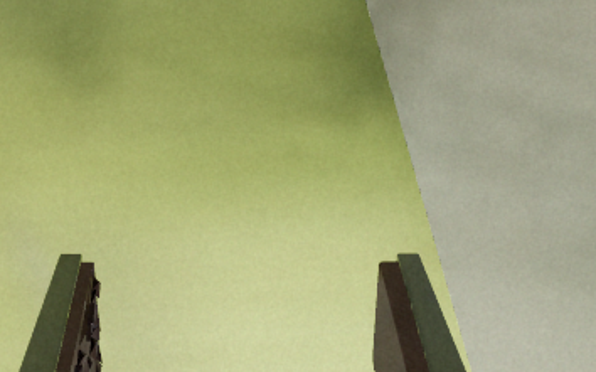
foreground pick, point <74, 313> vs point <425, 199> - point <74, 313>
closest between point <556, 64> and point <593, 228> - point <556, 64>
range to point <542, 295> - 25.5 centimeters
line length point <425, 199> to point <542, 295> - 4.3 centimeters
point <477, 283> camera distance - 25.2 centimeters
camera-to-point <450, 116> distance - 21.3 centimeters
